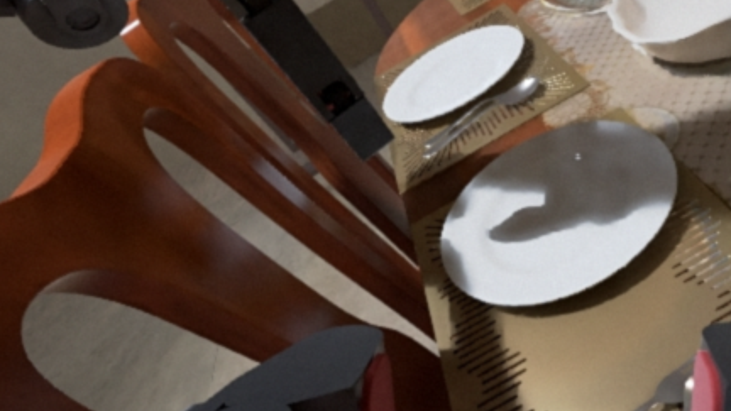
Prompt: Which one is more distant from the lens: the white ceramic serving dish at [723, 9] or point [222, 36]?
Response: Point [222, 36].

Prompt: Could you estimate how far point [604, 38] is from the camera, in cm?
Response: 72cm.

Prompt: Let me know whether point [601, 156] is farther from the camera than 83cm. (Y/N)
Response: N.

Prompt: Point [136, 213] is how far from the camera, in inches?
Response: 15in.

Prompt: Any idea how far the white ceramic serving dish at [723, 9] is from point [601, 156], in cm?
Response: 30cm.

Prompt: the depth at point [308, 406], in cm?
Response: 14cm.

